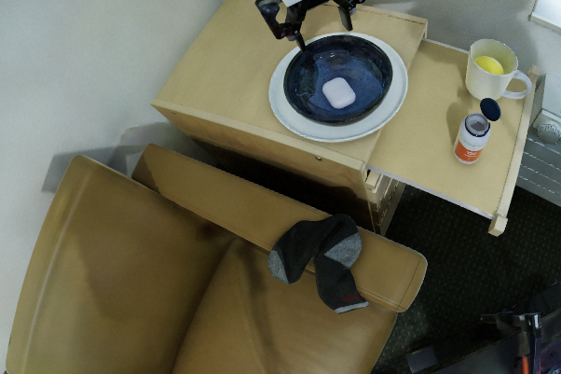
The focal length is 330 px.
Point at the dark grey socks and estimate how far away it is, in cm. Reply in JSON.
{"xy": [293, 255], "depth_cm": 55.4}
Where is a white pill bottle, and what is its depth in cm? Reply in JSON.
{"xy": [474, 136], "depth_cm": 45.2}
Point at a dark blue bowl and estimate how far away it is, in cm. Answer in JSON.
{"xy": [360, 64], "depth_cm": 54.9}
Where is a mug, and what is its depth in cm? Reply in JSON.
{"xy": [479, 85], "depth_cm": 50.3}
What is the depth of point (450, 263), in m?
1.140
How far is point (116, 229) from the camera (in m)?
0.612
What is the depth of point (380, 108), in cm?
54.6
